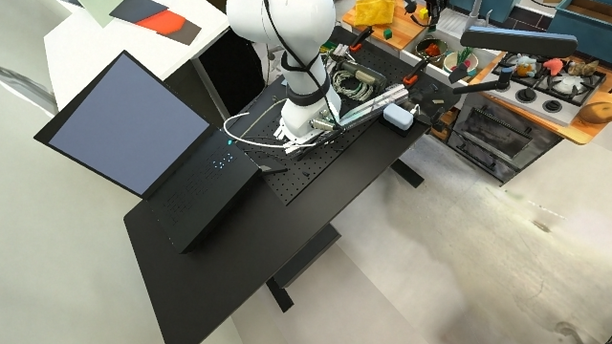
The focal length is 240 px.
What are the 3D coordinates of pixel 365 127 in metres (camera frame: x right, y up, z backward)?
(0.200, 0.146, -0.777)

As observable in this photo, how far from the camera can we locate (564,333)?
0.948 meters

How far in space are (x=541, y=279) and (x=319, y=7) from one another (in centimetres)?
143.7

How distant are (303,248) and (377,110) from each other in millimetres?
853

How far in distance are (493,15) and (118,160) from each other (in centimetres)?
143.6

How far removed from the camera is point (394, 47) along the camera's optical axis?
106.0 cm

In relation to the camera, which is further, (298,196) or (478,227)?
(478,227)

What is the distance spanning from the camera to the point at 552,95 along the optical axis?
74.8cm

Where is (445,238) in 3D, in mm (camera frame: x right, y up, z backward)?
(733, -348, -1216)

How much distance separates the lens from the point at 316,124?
2.338 ft

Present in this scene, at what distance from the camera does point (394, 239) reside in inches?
51.08

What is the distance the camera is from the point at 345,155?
77.9cm

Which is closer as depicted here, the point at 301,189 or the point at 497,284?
the point at 301,189

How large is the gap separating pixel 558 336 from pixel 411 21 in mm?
1500

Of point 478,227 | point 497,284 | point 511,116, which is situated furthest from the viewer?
point 478,227

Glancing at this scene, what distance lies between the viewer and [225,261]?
791 millimetres

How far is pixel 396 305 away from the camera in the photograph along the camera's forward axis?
1187mm
